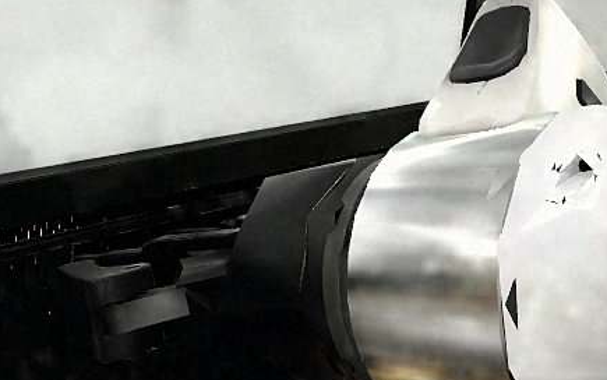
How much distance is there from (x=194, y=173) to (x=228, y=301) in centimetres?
7.5

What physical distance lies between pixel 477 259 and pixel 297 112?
0.593 feet

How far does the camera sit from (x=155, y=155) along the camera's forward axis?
31.1 centimetres

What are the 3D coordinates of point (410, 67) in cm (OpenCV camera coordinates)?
(5.0, -5.7, 39.6)

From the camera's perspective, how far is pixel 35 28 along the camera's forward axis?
26.8cm

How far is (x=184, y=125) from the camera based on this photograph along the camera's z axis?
1.047 feet

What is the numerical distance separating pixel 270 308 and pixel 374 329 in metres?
0.047

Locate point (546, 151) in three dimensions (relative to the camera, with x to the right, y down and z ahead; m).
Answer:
(0.055, -0.009, 0.190)

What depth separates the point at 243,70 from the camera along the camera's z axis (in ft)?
1.083

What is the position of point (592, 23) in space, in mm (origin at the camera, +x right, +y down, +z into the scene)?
(167, -97, 490)

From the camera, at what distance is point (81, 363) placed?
35.5 cm

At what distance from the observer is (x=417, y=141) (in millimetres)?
227

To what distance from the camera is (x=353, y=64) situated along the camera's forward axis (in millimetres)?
370

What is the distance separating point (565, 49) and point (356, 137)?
145 mm

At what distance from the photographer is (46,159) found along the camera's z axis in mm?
285

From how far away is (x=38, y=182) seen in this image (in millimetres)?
281
